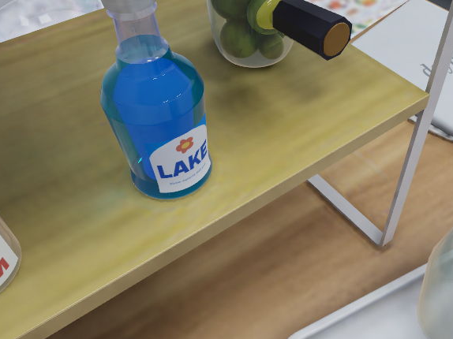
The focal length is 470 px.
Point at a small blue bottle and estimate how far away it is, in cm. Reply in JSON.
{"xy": [158, 107], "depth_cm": 17.6}
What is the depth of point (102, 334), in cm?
34.8
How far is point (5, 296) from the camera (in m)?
0.186
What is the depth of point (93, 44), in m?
0.304
